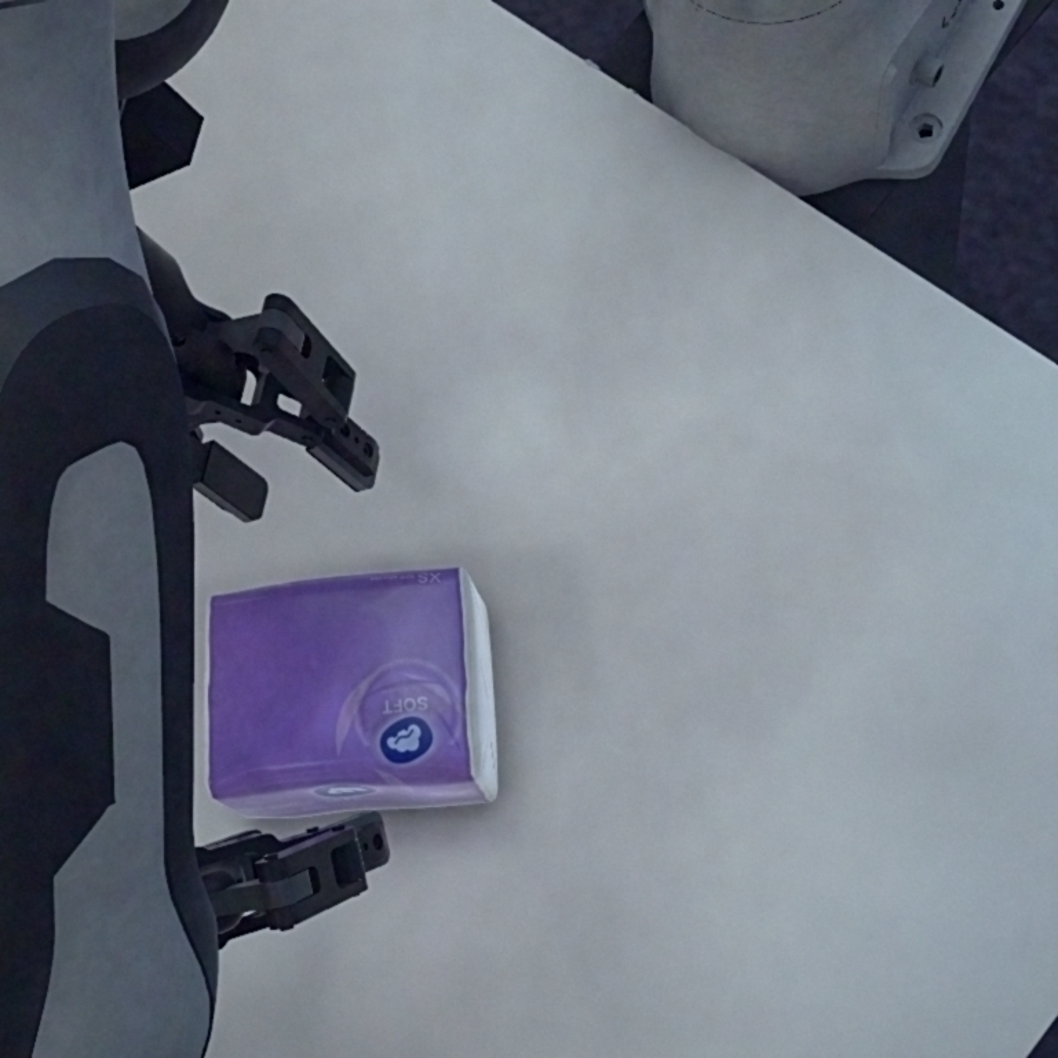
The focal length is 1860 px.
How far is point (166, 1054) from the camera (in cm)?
46.7
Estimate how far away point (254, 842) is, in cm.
69.9
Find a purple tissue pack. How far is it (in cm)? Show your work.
Position in the image: (342, 660)
Edges: (204, 705), (492, 682)
Apparent size = sqrt((492 - 204)**2 + (705 - 682)**2) = 289 px
Actual size ~ 13.0 cm
Distance from the camera = focal length * actual size / apparent size = 1860 * 13.0 / 289 = 83.7 cm
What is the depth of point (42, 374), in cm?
36.8
